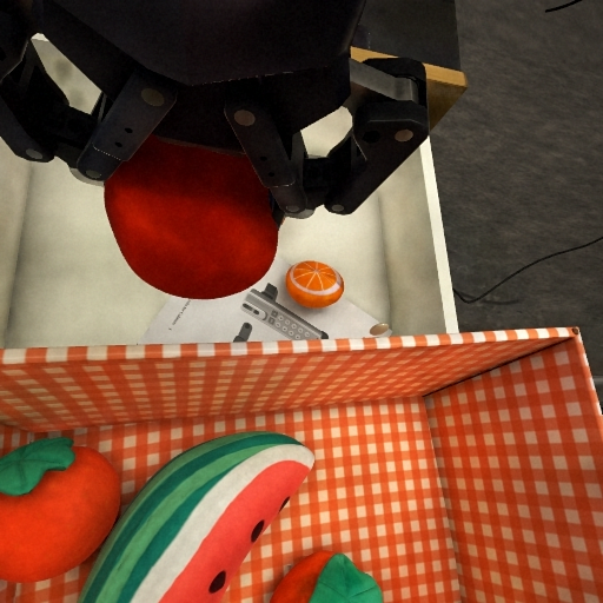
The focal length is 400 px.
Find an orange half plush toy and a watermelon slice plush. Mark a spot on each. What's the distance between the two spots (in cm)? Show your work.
Orange half plush toy: pixel (303, 277), depth ≈ 38.3 cm
Watermelon slice plush: pixel (206, 509), depth ≈ 15.3 cm
Difference in the image plane ≈ 10.9 cm
Depth difference = 38.3 - 15.3 = 23.0 cm
Total distance = √(difference in the image plane² + depth difference²) = √(10.9² + 23.0²) = 25.5 cm
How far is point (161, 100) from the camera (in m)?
0.112
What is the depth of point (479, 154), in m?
1.593
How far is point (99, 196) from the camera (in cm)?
39.5
